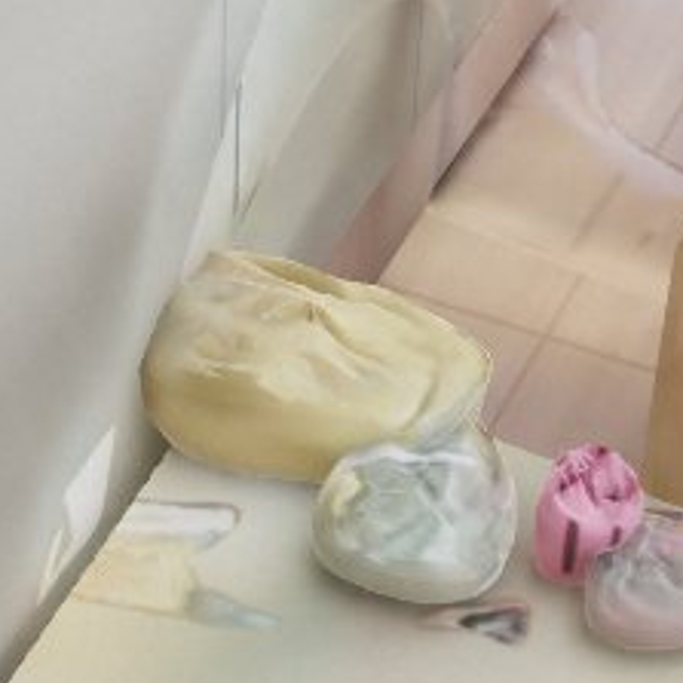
Pixel 595,513 is how far from the camera? I need it in meters. 2.17 meters
What is the true 3D distance from the yellow bag at 326,366 to the white bag at 421,500? I need it in meters. 0.12 meters
Distance of the white bag at 421,500 from the lens? I need it in meters. 2.17 meters
The yellow bag at 326,366 is how far from the camera? I need it in meters. 2.21 meters
Guess how far pixel 19,678 is from the lens. I need it in meters. 2.12 meters
How much distance lies between pixel 641,604 and pixel 595,513, point to point? I need it in meters. 0.08 meters
